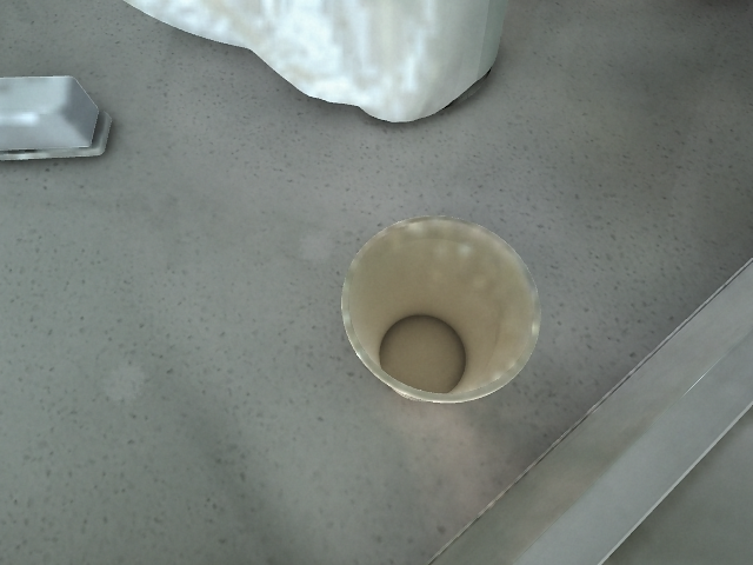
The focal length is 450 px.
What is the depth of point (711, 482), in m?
0.171
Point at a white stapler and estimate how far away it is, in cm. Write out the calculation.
Position in the image: (59, 106)
Edges: (55, 76), (55, 157)
Apparent span = 157 - 76 = 81 px
True span ~ 6.2 cm
Depth = focal length * true span / apparent span = 450 * 6.2 / 81 = 34.4 cm
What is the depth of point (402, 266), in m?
0.249
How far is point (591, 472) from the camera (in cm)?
19.4
